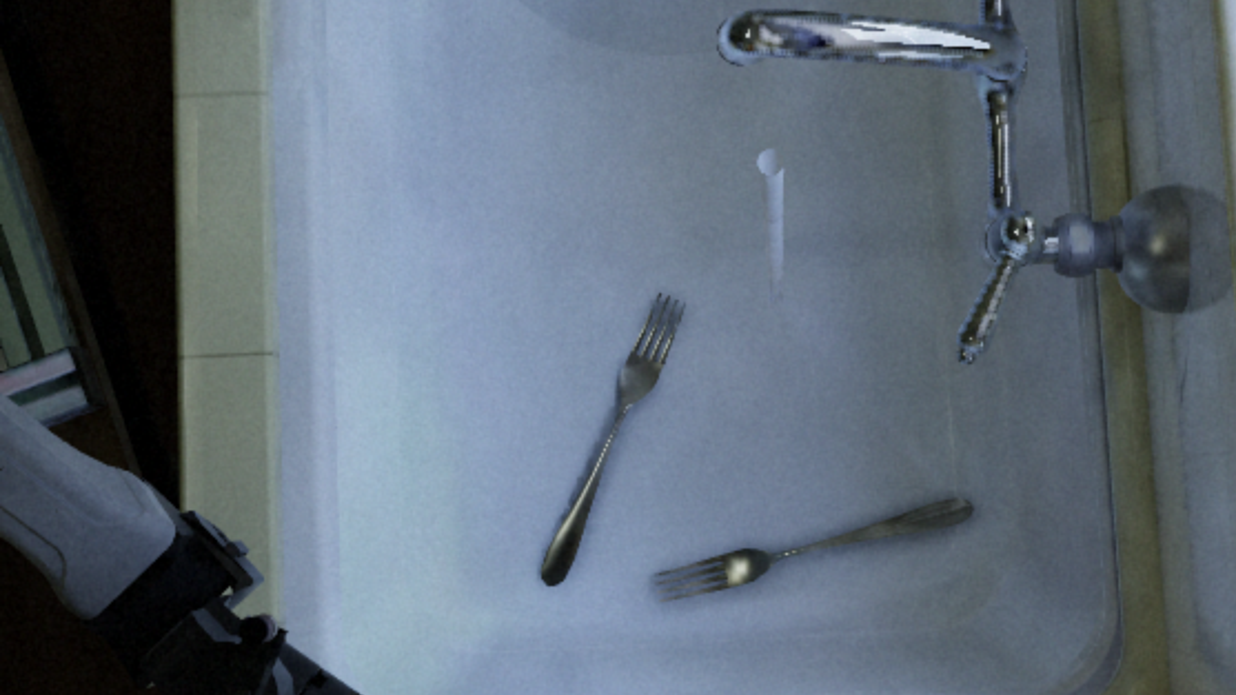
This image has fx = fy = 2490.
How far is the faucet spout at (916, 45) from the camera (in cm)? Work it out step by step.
Physical size ≈ 16.7 cm
Opposite edges: (721, 35), (1025, 51)
Apparent size = √((1025 − 721)² + (51 − 35)²) = 304 px
Distance from the camera = focal length × physical size ÷ apparent size = 2490 × 16.7 ÷ 304 = 136.8 cm
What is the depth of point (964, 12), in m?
1.66
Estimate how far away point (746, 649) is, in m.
1.55
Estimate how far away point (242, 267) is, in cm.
147.2
